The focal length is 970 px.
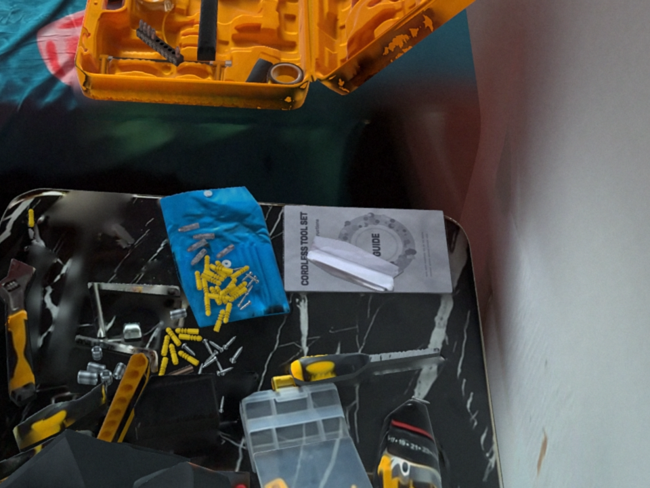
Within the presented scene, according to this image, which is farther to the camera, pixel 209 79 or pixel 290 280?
pixel 209 79

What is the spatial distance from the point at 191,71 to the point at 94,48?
5.11 inches

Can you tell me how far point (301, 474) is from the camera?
0.862 meters

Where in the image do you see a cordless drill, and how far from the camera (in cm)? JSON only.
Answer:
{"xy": [405, 454], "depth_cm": 86.3}

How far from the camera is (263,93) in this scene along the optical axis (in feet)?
3.865

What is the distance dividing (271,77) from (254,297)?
325 mm

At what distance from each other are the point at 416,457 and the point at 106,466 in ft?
1.211

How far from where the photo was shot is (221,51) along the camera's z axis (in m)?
1.254

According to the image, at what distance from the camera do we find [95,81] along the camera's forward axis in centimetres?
115.7

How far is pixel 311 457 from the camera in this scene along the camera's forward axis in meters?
0.873

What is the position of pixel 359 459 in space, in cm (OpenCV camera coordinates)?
(3.1, 19.4, 87.8)

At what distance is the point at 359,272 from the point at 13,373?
1.209ft

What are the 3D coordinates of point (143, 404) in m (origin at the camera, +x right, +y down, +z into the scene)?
(-0.167, 0.149, 0.892)

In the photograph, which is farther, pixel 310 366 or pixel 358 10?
pixel 358 10

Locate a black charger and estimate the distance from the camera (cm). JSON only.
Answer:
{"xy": [177, 396], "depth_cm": 90.2}

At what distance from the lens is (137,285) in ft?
3.286

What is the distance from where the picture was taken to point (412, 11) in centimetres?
109.7

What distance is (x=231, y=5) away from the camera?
131.9cm

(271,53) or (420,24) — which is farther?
(271,53)

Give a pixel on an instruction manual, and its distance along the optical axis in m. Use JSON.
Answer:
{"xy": [418, 257], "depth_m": 1.070}

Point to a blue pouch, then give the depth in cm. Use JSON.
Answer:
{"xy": [233, 211], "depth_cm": 108.0}
